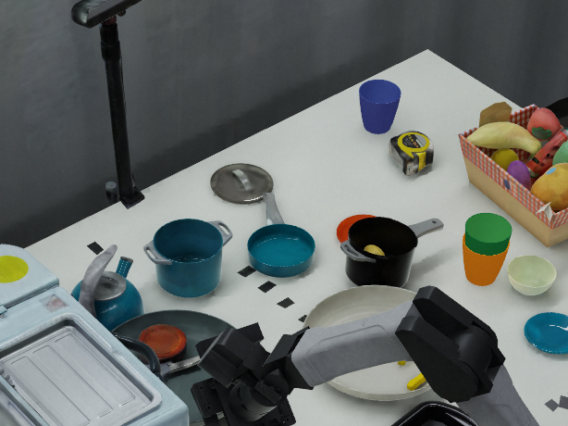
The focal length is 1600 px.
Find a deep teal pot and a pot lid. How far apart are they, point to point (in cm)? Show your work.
Deep teal pot: at (193, 256), depth ~ 267.7 cm
Pot lid: at (246, 190), depth ~ 280.0 cm
Offset across the image ~ 14.8 cm
Depth offset = 280.0 - 267.7 = 12.3 cm
Distance = sqrt(offset across the image**2 + depth offset**2) = sqrt(14.8**2 + 12.3**2) = 19.2 cm
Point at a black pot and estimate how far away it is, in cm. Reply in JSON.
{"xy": [367, 272], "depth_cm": 259.9}
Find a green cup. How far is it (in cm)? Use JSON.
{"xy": [491, 242], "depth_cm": 267.1}
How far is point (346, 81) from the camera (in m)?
3.550
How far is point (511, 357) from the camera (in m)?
2.554
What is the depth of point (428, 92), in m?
3.068
